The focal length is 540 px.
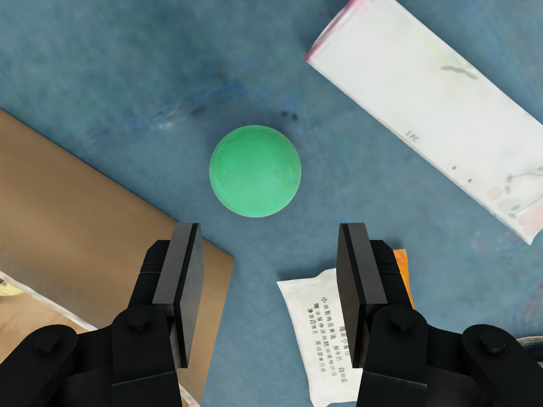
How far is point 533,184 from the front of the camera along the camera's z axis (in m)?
0.35

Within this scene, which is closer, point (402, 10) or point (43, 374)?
point (43, 374)

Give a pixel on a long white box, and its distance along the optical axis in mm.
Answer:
(366, 35), 322 mm

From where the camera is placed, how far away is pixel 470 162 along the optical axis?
1.130 feet

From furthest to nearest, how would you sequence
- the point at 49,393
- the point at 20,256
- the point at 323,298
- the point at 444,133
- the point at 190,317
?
the point at 323,298 → the point at 444,133 → the point at 20,256 → the point at 190,317 → the point at 49,393

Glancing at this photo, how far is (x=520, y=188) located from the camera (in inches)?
13.70

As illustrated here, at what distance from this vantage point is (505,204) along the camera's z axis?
0.35 m

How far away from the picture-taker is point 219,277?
1.298 feet

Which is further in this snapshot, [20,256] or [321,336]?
[321,336]

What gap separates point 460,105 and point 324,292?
0.556ft

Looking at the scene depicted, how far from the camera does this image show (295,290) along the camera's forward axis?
421 millimetres

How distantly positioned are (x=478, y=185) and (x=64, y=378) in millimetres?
299

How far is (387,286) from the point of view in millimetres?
139

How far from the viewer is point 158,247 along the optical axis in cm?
15.3

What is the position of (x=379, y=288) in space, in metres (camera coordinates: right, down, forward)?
(0.026, 0.021, 0.132)

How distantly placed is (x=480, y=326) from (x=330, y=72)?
0.777ft

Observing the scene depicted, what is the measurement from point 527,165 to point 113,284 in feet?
0.86

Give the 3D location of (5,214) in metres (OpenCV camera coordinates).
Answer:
(-0.150, 0.006, 0.307)

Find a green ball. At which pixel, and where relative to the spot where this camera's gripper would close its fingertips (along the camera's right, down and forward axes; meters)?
(257, 162), offset (-0.008, -0.042, 0.181)
